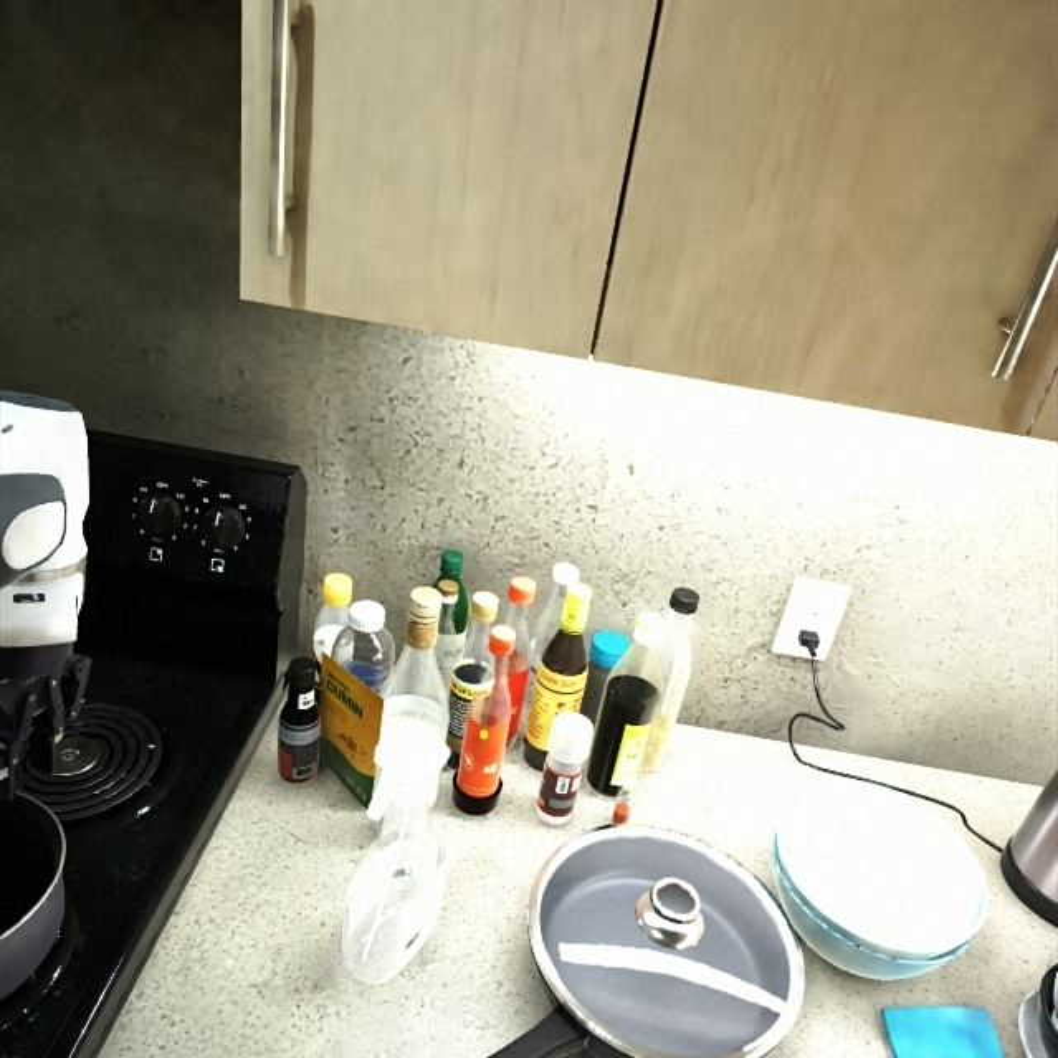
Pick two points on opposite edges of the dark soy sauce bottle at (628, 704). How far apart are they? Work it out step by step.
Actual size ≈ 6.8 cm
Endpoints: (602, 698), (657, 712)
Size in pixels = √((657 − 602)² + (712 − 698)²) = 57 px
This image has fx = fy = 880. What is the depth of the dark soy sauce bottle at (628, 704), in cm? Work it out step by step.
Distance from the camera = focal length × actual size ÷ size in pixels = 880 × 6.8 ÷ 57 = 105.0 cm
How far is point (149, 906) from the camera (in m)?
0.82
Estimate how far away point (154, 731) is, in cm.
100.9
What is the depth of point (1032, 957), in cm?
99.5
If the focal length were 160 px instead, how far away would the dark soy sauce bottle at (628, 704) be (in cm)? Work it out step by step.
Distance from the camera = focal length × actual size ÷ size in pixels = 160 × 6.8 ÷ 57 = 19.1 cm
